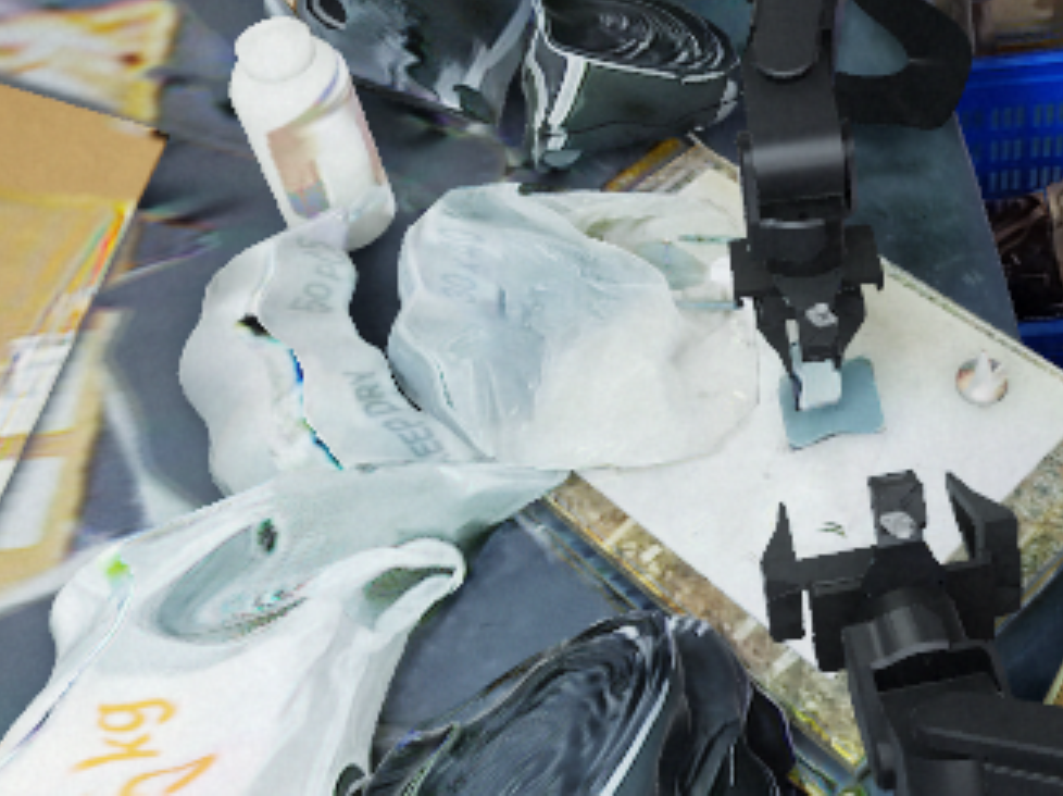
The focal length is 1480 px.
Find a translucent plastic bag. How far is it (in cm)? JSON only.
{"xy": [526, 334], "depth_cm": 108.7}
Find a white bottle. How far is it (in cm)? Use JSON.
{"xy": [311, 177], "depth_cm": 118.2}
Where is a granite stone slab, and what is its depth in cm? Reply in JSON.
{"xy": [1048, 517], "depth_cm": 100.4}
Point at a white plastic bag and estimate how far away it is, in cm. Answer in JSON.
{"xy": [184, 663], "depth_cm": 94.2}
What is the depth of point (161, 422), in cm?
115.6
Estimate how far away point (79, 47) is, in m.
1.48
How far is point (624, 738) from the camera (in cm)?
78.0
